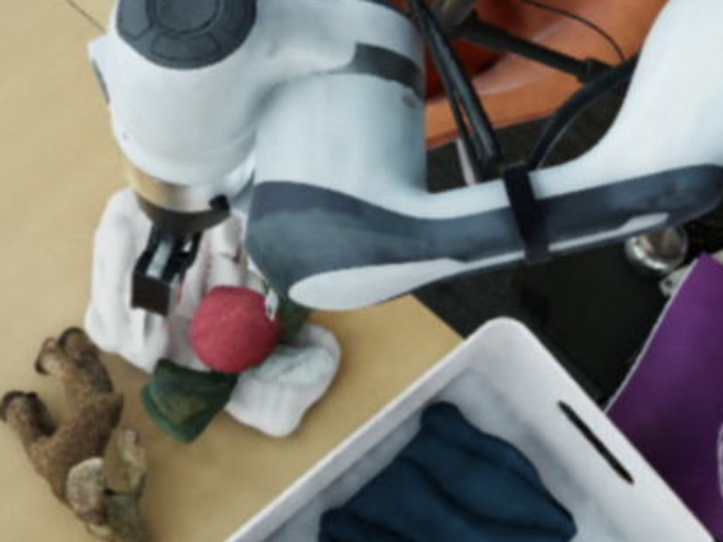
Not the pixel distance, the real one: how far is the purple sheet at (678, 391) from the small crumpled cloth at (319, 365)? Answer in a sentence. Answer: From the purple sheet at (678, 391) to the small crumpled cloth at (319, 365) it is 0.352 m.
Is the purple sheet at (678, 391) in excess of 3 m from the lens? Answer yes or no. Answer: No
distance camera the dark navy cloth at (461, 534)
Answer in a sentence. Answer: The dark navy cloth at (461, 534) appears at a camera distance of 1.079 m.
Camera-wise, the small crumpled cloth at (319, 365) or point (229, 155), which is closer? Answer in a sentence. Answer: Of the two, the small crumpled cloth at (319, 365) and point (229, 155), the one nearest the camera is point (229, 155).
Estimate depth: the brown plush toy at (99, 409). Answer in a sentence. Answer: The image puts the brown plush toy at (99, 409) at a depth of 1.044 m.
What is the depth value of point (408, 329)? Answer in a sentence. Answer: From the viewpoint of this photo, point (408, 329) is 1.187 m away.
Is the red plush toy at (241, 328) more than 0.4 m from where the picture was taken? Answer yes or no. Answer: Yes
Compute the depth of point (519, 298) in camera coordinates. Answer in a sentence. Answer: Seen from the camera, point (519, 298) lies at a depth of 1.194 m.
